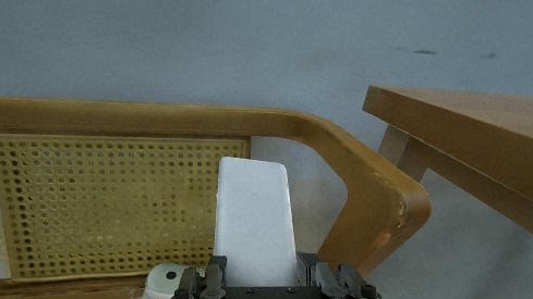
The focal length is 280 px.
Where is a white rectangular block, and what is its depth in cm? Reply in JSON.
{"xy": [263, 256], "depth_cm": 19.5}
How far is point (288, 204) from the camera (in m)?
0.23
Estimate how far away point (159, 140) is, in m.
0.39
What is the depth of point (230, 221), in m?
0.22
